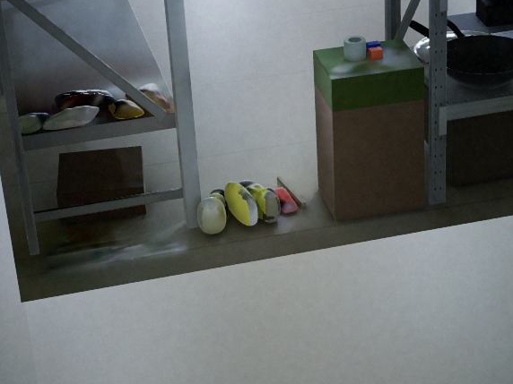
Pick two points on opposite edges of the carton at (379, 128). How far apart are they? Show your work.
Actual span ≈ 36.5 cm
Edge pixels: (315, 131), (424, 127)
Span in the image = √((424 - 315)² + (131 - 127)²) = 109 px
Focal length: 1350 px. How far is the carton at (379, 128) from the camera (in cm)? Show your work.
Depth = focal length · actual span / span in the image = 1350 · 36.5 / 109 = 452.1 cm
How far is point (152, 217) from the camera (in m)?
4.389
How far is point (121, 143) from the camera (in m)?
4.874
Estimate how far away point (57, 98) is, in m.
4.243
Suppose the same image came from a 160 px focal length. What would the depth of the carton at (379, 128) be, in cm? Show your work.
Depth = focal length · actual span / span in the image = 160 · 36.5 / 109 = 53.6 cm
